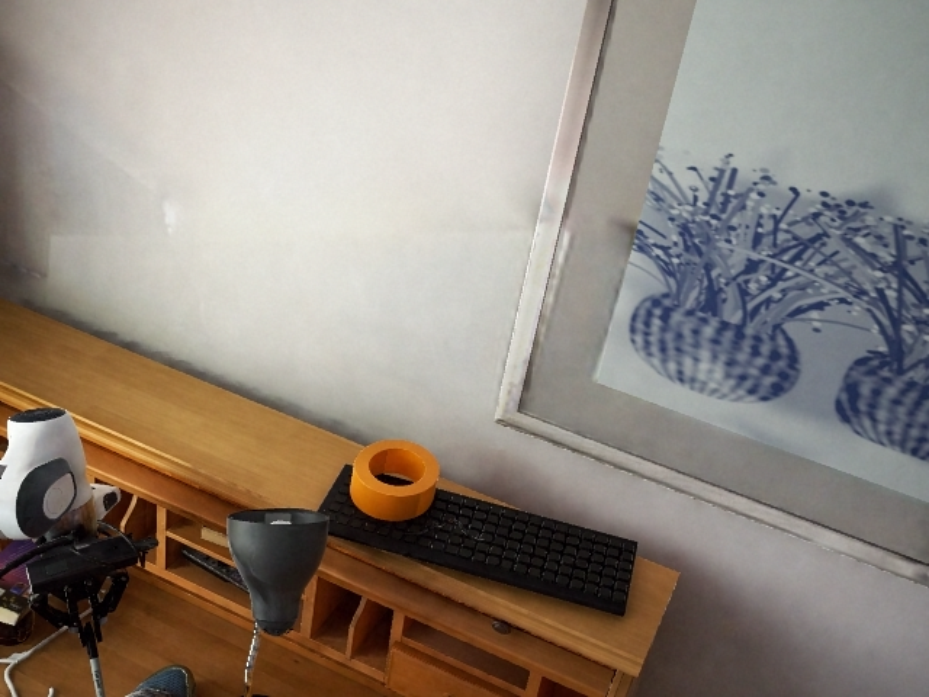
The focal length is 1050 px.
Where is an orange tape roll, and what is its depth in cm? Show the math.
Location: (424, 466)
Opposite edges: (353, 473), (435, 486)
Size in pixels = sqrt((435 - 353)^2 + (486 - 473)^2) = 83 px
Actual size ≈ 11.4 cm
Distance from the camera = focal length * actual size / size in pixels = 1050 * 11.4 / 83 = 144.2 cm
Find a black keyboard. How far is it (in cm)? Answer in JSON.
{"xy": [604, 559], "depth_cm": 143.3}
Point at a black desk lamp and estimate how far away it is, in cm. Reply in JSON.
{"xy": [264, 537], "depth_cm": 126.0}
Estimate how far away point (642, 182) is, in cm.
129.4
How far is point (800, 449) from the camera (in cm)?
134.8
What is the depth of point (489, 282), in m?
1.45
